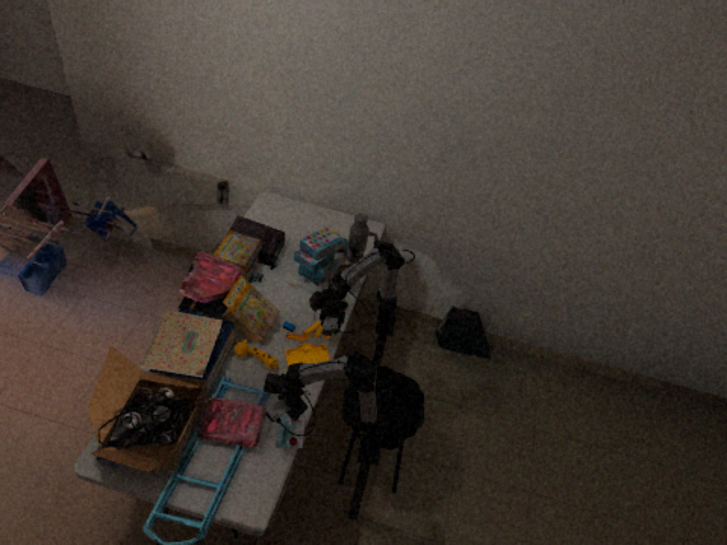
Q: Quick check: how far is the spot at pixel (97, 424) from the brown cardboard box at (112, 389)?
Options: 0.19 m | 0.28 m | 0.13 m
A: 0.13 m
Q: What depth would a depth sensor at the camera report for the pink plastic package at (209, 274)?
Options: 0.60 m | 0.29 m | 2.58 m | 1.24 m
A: 2.58 m
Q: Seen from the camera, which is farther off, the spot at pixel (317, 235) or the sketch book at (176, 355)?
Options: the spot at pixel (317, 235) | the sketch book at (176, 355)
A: the spot at pixel (317, 235)
